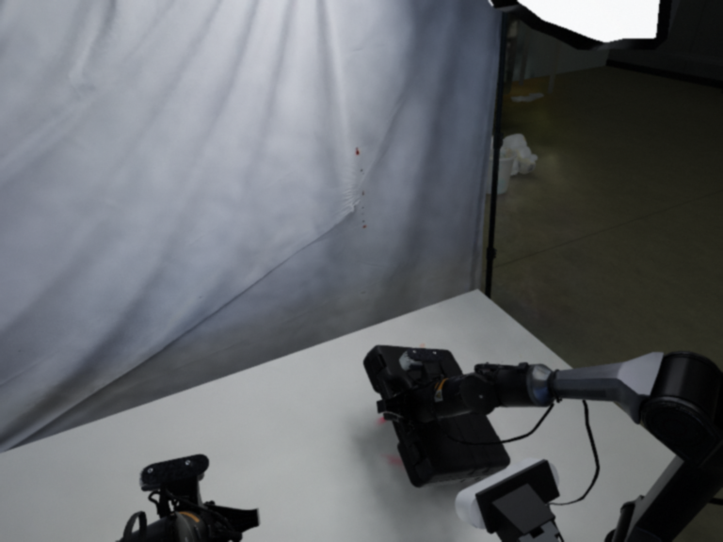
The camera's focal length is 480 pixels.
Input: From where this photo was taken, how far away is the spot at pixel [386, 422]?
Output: 102.6 centimeters
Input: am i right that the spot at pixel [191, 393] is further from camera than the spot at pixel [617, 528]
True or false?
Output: true
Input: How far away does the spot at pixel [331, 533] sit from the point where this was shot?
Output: 83.7 centimeters
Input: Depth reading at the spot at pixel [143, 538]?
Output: 43.0 centimeters
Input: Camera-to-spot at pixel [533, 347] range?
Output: 120.1 centimeters
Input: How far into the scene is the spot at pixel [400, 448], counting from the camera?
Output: 82.8 centimeters
